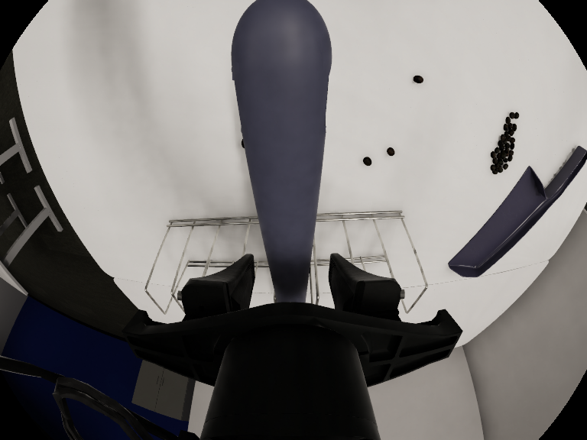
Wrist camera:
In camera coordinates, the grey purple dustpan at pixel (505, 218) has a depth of 25.9 cm.
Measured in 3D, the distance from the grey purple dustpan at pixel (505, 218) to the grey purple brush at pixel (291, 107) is 40.6 cm.
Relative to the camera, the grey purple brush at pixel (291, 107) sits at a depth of 5.6 cm.
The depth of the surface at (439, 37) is 13.0 cm.
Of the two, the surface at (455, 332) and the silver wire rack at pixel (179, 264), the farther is the silver wire rack at pixel (179, 264).
